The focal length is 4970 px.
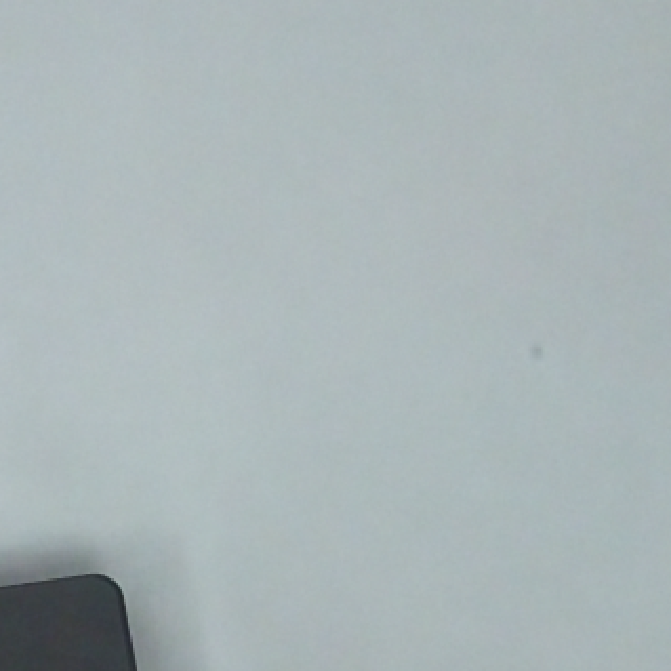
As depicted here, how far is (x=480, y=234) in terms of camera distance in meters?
0.81

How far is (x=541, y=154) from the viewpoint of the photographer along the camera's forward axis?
0.81 meters

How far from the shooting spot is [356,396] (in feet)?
2.60

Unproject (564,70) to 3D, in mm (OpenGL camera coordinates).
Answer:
(38, 43, -817)

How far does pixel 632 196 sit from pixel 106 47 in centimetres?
8.9

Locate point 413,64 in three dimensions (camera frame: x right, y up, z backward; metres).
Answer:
(0.013, 0.044, -0.814)

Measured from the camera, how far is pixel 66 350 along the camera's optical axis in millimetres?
790

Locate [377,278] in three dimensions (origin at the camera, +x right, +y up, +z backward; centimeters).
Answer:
(0.7, 0.9, -80.1)

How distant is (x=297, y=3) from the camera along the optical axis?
0.81 meters

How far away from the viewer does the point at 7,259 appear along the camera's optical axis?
2.604 feet

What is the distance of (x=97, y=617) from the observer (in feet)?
2.50

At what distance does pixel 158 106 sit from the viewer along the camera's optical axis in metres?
0.81

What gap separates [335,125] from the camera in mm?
808
